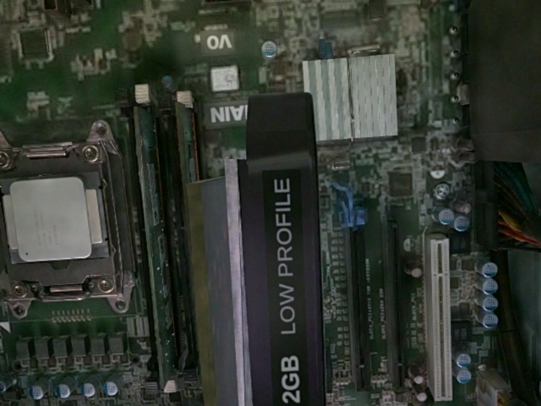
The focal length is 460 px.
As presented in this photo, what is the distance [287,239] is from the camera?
0.188 feet

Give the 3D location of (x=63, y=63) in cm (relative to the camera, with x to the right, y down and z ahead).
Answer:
(-10.6, -7.2, 23.5)

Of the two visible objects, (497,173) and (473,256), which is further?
(473,256)

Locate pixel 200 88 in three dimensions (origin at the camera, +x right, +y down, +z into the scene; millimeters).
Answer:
(-36, -59, 234)

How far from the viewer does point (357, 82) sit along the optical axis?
8.78 inches

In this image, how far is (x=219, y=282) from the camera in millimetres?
65

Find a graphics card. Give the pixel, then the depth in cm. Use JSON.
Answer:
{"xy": [233, 225], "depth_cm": 5.7}

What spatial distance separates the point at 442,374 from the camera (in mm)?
237

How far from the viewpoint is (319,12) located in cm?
22.8

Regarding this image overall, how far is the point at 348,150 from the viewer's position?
23.6cm

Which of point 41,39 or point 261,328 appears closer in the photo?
point 261,328

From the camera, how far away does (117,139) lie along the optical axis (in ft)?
0.783

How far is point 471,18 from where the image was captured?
20.0 cm

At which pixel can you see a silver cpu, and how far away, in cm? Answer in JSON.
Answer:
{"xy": [77, 219], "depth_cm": 23.3}

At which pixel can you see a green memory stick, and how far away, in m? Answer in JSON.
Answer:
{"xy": [152, 234], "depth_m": 0.216}

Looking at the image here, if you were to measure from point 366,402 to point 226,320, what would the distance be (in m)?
0.212

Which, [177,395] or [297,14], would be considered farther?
[177,395]

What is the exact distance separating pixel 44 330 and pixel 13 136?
0.106 meters

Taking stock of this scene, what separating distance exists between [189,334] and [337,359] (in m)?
0.082

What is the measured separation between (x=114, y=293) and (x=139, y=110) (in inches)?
3.91
